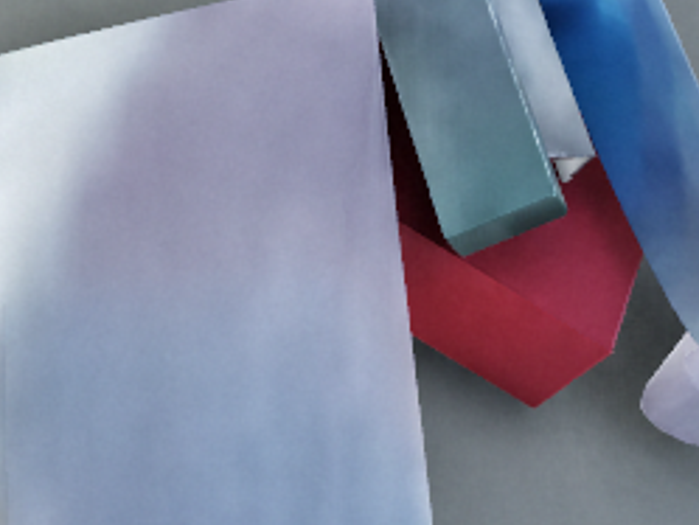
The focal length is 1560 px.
| the white tube at (254, 200) observed depth | 144 millimeters |
| pixel (175, 88) z-depth | 158 millimeters |
| pixel (579, 200) camera depth | 182 millimeters |
